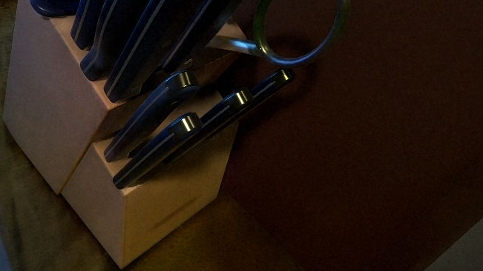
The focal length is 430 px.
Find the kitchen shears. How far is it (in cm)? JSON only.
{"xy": [334, 33], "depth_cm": 19.8}
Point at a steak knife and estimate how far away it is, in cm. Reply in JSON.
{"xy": [179, 136], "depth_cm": 19.4}
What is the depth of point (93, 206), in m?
0.324
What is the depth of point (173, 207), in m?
0.342
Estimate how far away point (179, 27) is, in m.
0.178
